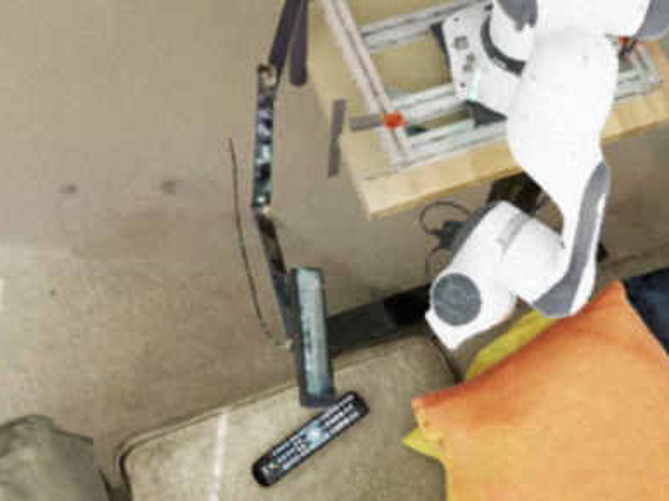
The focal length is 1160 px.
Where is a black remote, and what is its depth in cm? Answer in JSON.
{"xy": [334, 420], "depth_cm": 189.9}
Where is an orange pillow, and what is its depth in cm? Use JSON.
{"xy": [592, 375], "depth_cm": 179.8}
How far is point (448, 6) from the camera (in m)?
1.995
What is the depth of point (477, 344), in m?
2.054
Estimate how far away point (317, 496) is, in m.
1.863
